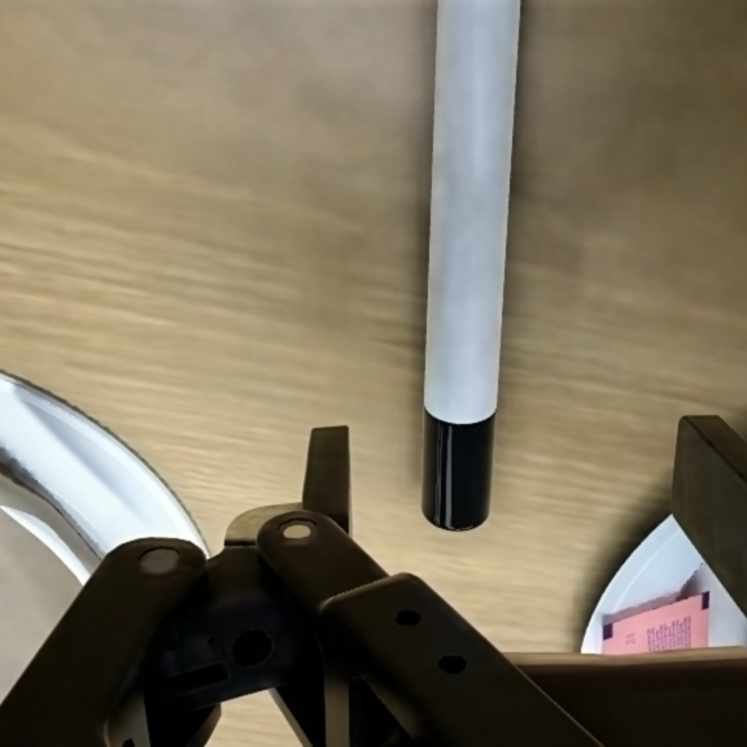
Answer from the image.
the spot at pixel column 78, row 170 left-right relation to gripper: left
L/R of the spot at pixel column 5, row 29 w.r.t. gripper: left
depth to the white pen near column 466, row 116 (cm): 17.3
left-right and up-down from the gripper's centerline to the white pen near column 466, row 116 (cm; positive means right and up): (-0.8, 6.3)
